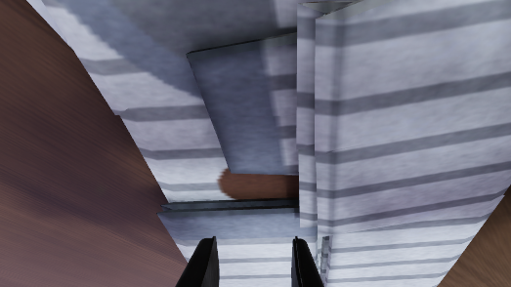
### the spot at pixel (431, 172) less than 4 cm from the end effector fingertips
No.

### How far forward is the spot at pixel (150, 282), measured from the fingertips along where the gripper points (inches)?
The spot at pixel (150, 282) is 5.4 in ahead.

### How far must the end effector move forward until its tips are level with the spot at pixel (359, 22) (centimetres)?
Close to 2.4 cm.

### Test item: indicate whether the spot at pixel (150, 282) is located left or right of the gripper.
Confirmed: left.

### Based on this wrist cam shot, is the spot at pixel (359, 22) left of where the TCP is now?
No.

